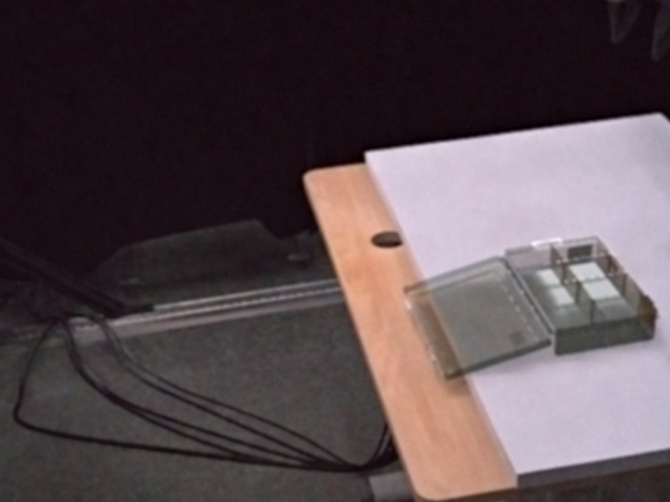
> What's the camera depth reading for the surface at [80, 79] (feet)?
approx. 8.5 feet
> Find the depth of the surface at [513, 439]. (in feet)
approx. 4.2 feet
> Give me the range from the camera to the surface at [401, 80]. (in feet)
approx. 9.4 feet
